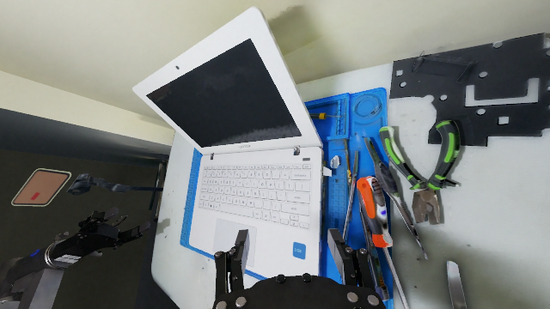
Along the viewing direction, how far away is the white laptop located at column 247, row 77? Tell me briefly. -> About 23.0 cm.
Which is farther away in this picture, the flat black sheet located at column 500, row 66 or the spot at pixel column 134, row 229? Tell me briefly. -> The spot at pixel column 134, row 229 is further.
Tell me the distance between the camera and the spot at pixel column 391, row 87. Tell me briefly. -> I'd estimate 25.6 cm.
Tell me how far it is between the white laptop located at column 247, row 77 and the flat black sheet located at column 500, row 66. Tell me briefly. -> It's about 27.4 cm.
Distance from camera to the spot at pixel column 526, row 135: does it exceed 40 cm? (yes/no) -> No.
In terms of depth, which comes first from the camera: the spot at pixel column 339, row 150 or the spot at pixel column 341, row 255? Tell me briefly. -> The spot at pixel column 341, row 255.
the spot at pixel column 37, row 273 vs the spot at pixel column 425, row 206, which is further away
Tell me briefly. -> Looks like the spot at pixel column 37, row 273.
